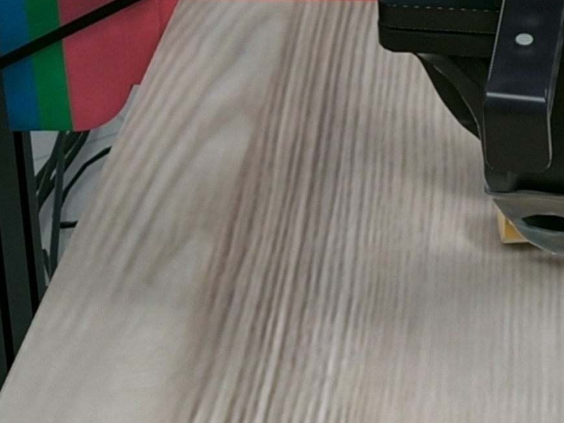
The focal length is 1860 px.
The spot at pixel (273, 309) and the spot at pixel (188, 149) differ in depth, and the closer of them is the spot at pixel (273, 309).
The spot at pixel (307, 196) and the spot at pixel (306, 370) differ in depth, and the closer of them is the spot at pixel (306, 370).
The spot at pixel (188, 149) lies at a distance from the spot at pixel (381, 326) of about 9.2 cm.
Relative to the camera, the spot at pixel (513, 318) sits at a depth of 37.9 cm.
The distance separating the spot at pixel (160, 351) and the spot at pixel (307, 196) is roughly 6.9 cm.
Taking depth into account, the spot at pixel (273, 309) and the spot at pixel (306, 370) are 2.4 cm apart.
